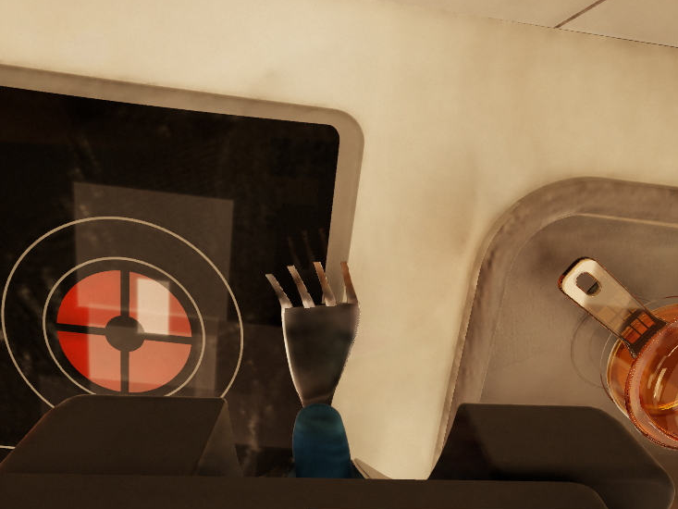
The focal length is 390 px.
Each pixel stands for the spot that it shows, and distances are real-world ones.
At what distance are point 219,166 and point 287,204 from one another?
0.089ft

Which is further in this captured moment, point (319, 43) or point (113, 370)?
point (113, 370)

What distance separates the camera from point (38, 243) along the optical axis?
0.14 m

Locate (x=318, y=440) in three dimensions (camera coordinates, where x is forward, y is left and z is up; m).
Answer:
(0.126, 0.007, -0.061)

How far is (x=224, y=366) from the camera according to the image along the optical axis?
155 millimetres

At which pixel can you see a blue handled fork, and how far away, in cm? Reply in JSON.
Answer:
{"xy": [322, 447], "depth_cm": 12.7}

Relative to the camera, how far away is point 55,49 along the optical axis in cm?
13.1

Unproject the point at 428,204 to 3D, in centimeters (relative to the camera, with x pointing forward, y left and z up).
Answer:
(14.6, -3.4, 1.9)

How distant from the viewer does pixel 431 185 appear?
5.70 inches

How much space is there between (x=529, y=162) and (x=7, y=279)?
0.20 m

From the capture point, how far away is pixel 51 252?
0.14 metres

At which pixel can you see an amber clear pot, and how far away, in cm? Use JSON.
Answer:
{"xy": [603, 309], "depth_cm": 19.8}

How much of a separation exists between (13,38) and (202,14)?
63 mm

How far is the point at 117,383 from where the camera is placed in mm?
156

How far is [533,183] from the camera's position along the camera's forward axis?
5.72 inches

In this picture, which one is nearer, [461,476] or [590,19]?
[461,476]

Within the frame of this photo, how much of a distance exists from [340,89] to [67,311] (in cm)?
13.1

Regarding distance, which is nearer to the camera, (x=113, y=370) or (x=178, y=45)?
(x=178, y=45)

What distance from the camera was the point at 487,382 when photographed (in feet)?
0.77
